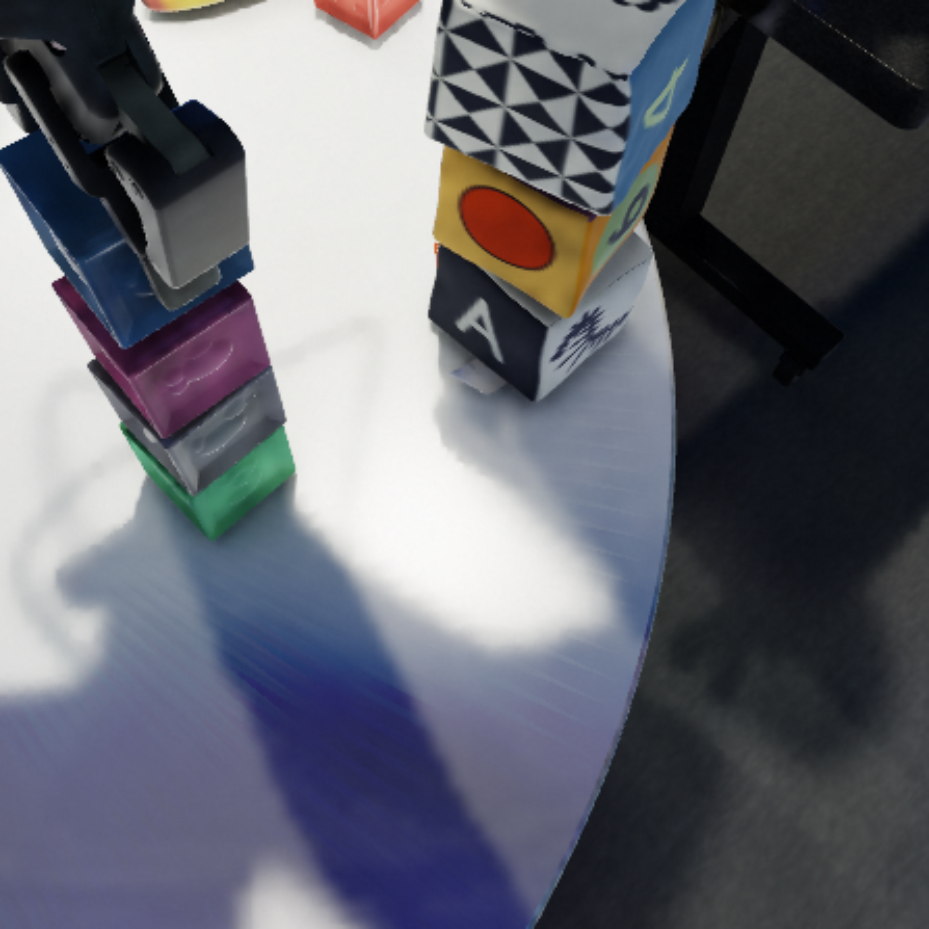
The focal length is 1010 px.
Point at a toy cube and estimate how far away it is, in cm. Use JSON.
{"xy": [479, 310], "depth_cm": 51.1}
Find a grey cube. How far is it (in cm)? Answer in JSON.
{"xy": [262, 412], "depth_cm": 45.4}
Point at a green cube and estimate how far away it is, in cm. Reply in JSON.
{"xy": [225, 497], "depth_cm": 48.0}
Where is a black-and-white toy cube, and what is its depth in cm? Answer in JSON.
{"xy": [614, 59], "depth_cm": 34.8}
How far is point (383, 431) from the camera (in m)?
0.529
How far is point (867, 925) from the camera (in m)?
1.081
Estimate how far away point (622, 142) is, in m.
0.370
